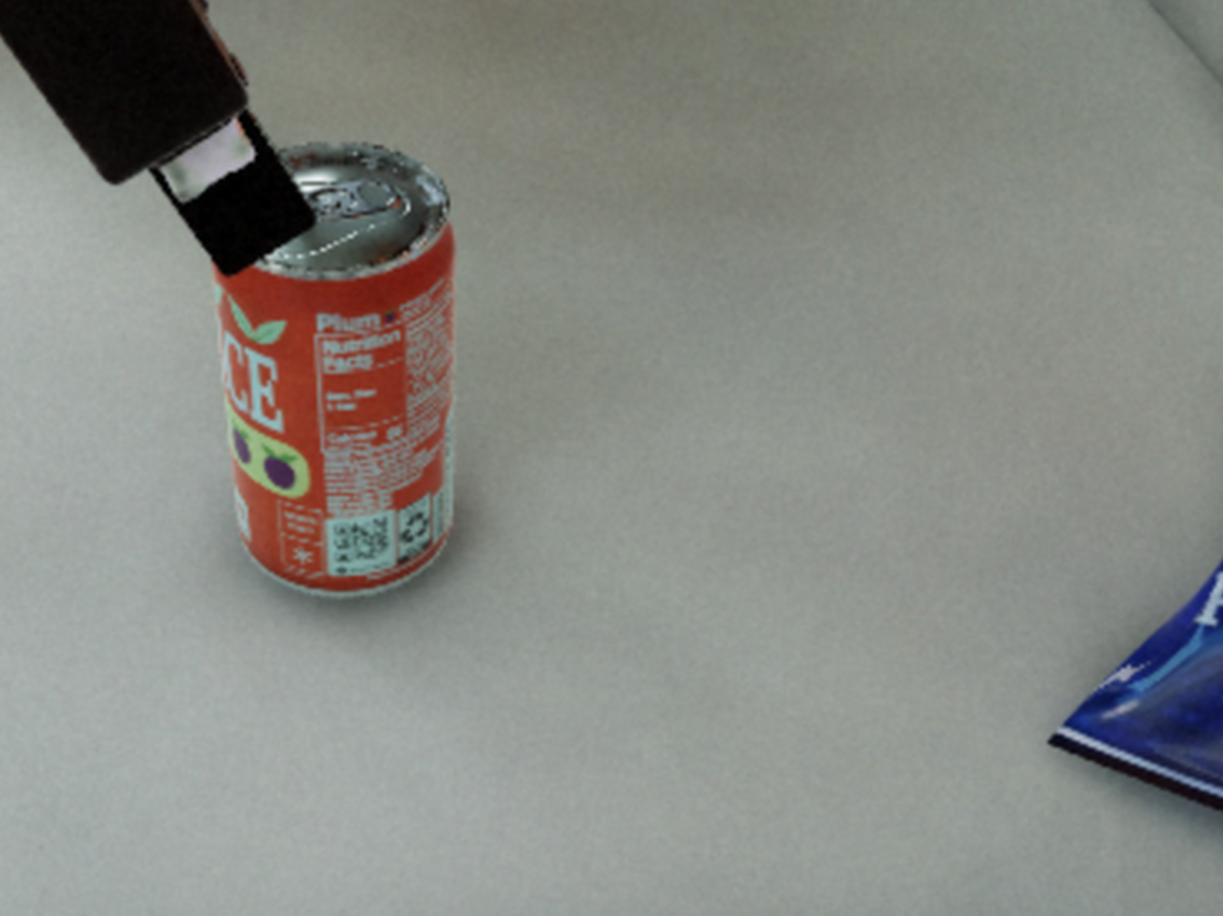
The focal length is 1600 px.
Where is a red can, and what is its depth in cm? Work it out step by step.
Pixel: (328, 434)
Edges: (333, 142), (333, 595)
Apparent size = 595 − 142 = 453 px
Physical size ≈ 11.2 cm
Distance = focal length × physical size ÷ apparent size = 1600 × 11.2 ÷ 453 = 39.6 cm
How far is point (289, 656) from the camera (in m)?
0.39
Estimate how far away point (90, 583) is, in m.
0.41
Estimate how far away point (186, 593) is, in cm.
40.8
